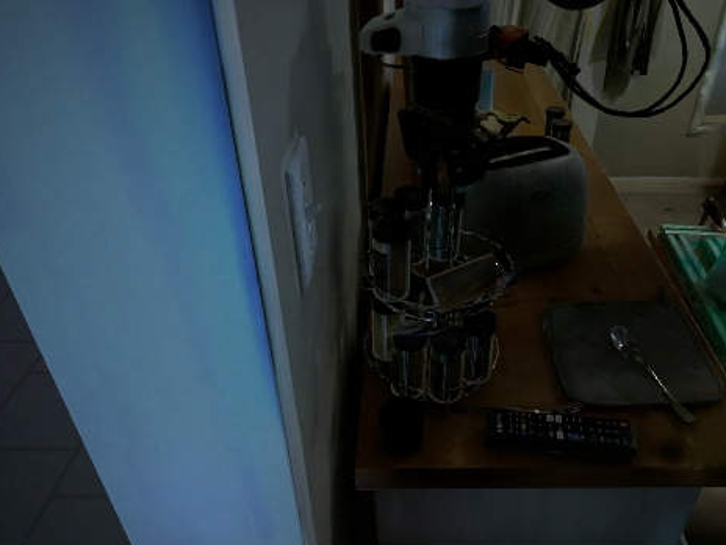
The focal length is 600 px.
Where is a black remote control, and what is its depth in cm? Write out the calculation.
Position in the image: (585, 442)
Opposite edges: (485, 427), (636, 440)
Apparent span = √((636 − 485)² + (440 − 427)²) = 152 px
Physical span ≈ 17.2 cm
Distance = focal length × physical span ÷ apparent span = 600 × 17.2 ÷ 152 = 67.9 cm
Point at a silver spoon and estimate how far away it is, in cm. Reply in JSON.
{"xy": [618, 340], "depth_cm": 83.4}
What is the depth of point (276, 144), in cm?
40.3
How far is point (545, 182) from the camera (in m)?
0.912
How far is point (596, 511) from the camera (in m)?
0.818
